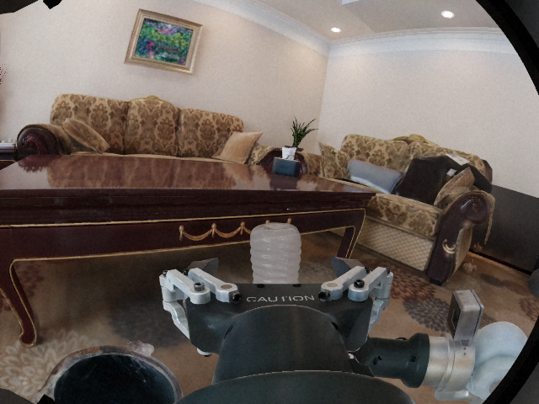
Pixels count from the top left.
**Lateral offset direction of the spot at pixel [110, 369] relative to the TCP: left or right?**
left

**To point directly at the translucent plastic bottle at pixel [268, 261], which way does the arm need to shift in the wrist camera view, upward or downward?**
down

**How far past the fingertips, in the pointing direction, is the translucent plastic bottle at pixel [268, 261]? Answer in cm. Roughly is fine.**
2 cm

**How far off is the spot at pixel [110, 369] from whoever took this picture? Answer in cm. Roughly is fine.**
36 cm

**Homework: given the wrist camera view, must the robot's hand move up or down to point directly at the spot at pixel [110, 369]?**
down

